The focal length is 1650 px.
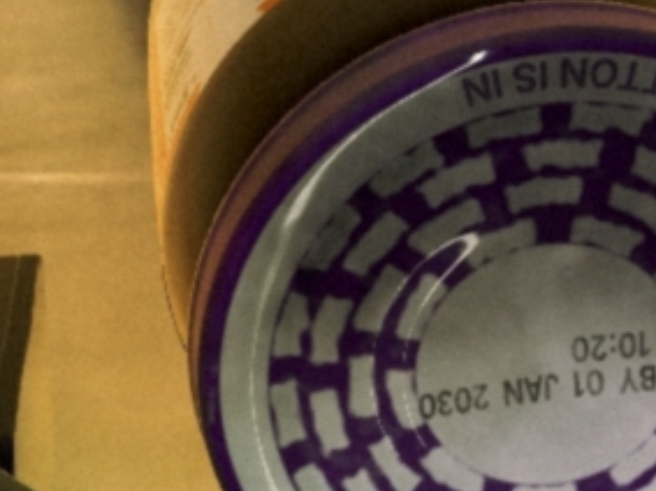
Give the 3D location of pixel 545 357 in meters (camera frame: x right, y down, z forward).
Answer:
(0.020, 0.011, 0.159)

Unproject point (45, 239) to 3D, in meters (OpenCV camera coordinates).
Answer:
(-0.049, -0.001, 0.285)

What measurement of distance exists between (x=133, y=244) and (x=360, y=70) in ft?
0.469

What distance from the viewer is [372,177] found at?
14.7cm

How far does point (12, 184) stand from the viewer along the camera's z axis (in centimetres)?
28.1

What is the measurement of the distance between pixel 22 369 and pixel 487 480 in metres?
0.051

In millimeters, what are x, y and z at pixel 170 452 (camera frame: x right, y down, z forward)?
(-29, 38, 304)

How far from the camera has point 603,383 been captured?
0.160m

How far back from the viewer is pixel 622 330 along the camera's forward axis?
0.519ft

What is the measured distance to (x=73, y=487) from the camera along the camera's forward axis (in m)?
0.304

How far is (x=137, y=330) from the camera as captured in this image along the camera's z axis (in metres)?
0.294

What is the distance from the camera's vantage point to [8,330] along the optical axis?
13.9 cm

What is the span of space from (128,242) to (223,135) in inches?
4.73

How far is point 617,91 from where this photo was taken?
0.147m

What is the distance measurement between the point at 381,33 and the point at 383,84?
0.018 meters

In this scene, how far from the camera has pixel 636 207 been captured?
15.3cm
